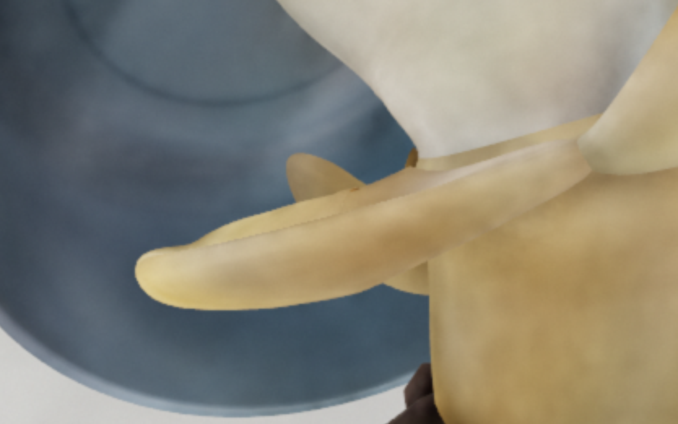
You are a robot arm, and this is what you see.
[INFO] camera range to the surface at (418,354): 0.233 metres.
[INFO] Euclidean the surface at (249,371)–the surface at (57,99): 0.055 metres.
[INFO] range to the surface at (345,385): 0.230 metres.
